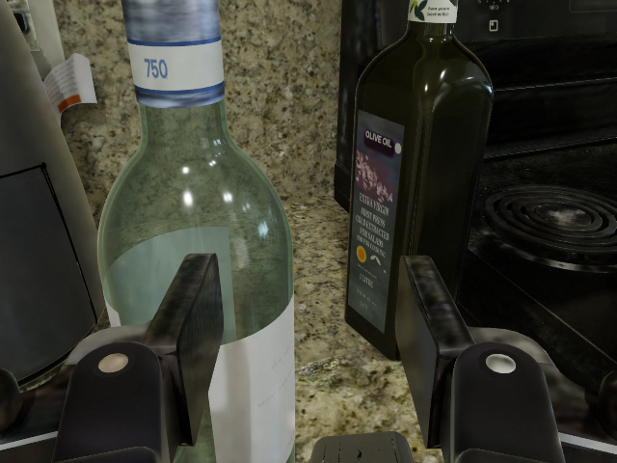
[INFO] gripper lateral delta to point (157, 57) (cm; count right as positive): -4.6
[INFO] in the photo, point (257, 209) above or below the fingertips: above
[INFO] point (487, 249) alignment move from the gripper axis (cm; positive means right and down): 16.9, 14.6
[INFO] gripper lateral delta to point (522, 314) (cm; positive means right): 16.1
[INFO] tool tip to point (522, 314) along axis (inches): 8.8
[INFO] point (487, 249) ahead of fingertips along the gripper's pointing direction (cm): 33.1
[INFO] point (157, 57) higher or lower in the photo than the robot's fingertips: higher
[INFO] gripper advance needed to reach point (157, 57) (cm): 5.8
